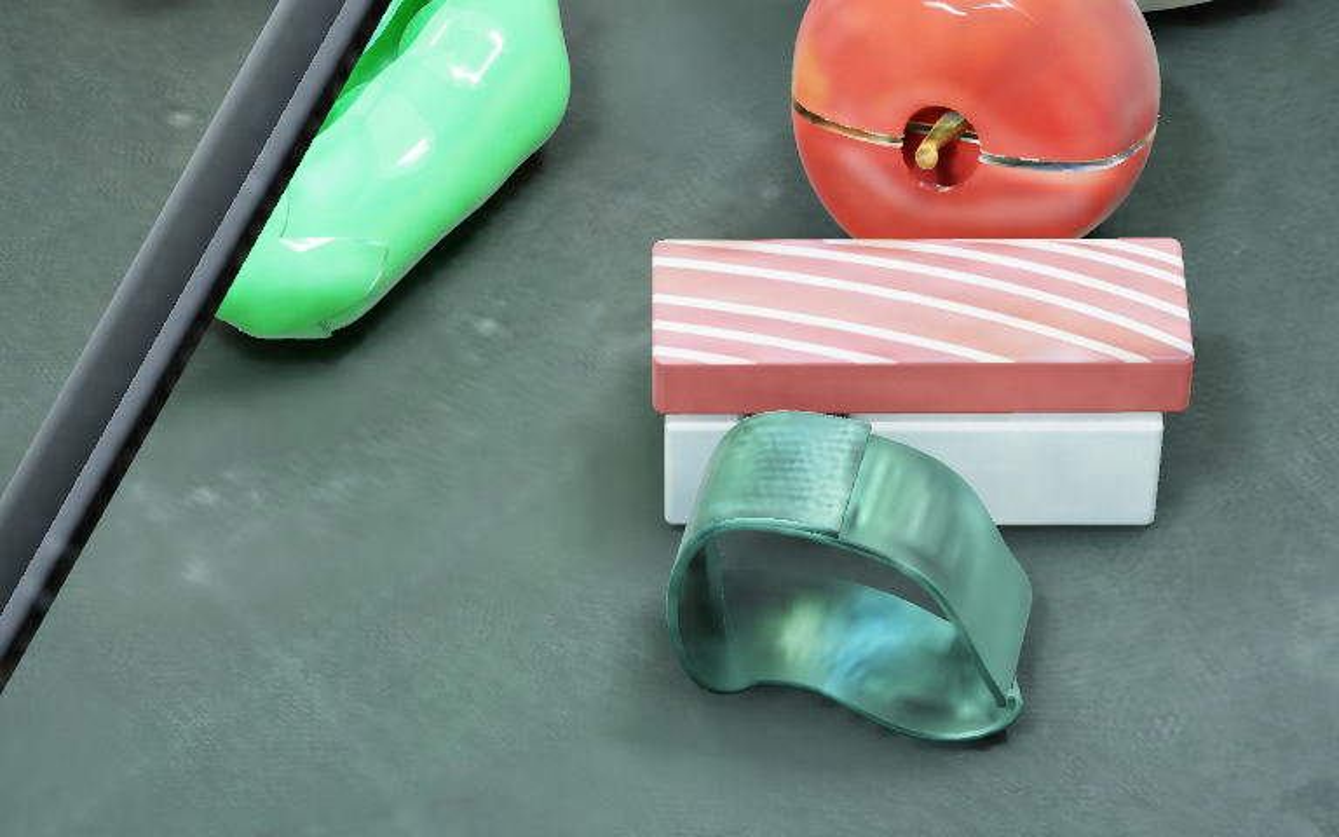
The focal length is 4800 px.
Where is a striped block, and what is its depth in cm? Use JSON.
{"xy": [910, 300], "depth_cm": 67.4}
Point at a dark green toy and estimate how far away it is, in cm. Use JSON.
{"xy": [839, 464], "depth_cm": 64.4}
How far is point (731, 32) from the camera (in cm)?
76.7
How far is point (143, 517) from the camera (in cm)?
69.0
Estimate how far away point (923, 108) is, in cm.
70.2
